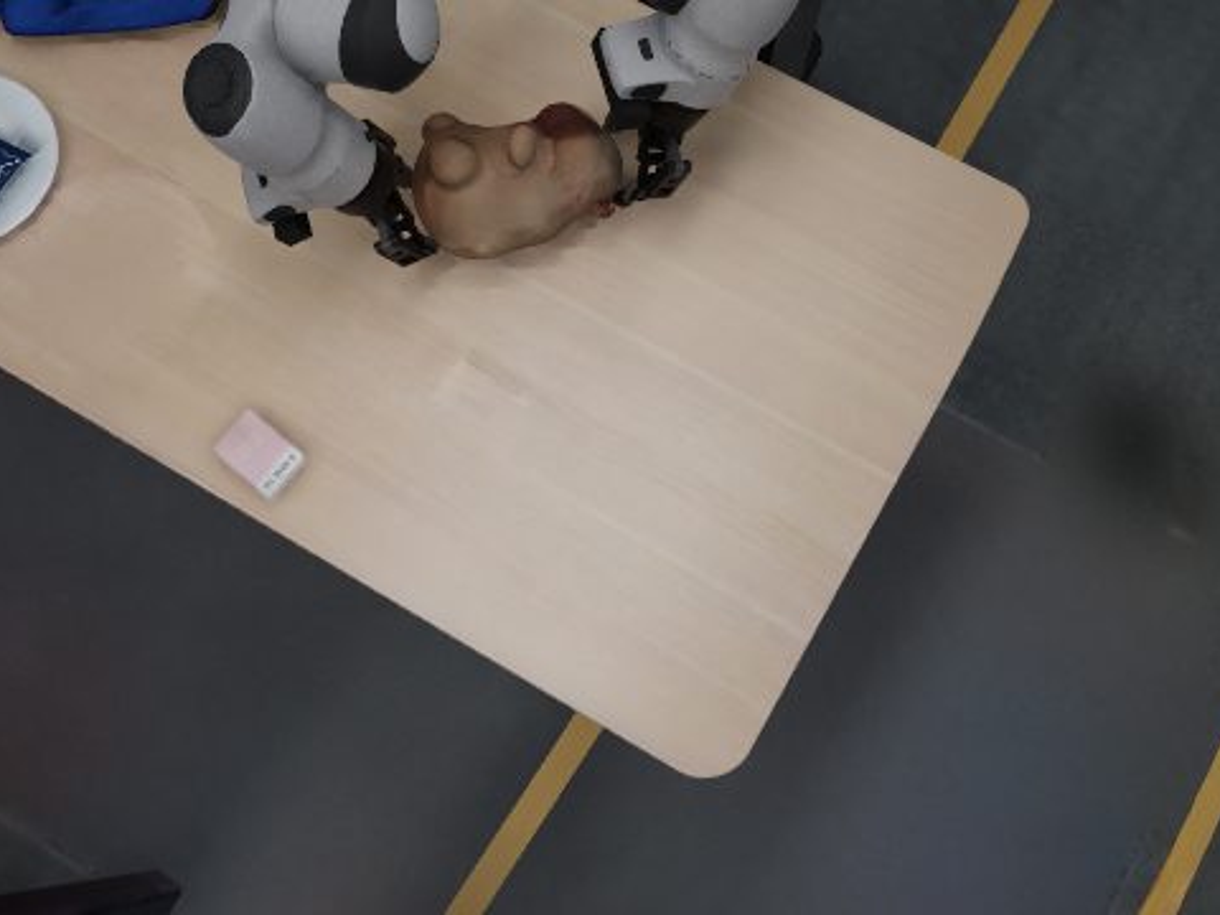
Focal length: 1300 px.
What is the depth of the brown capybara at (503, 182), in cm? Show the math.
Real size: about 21.0 cm
Edge pixels: (411, 190), (622, 172)
Size in the image = sqrt((622 - 411)^2 + (190 - 172)^2) = 212 px
Depth = focal length * real size / size in the image = 1300 * 21.0 / 212 = 128.8 cm
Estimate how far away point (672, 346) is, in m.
1.324
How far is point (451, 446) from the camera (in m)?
1.305
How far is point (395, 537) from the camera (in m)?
1.284
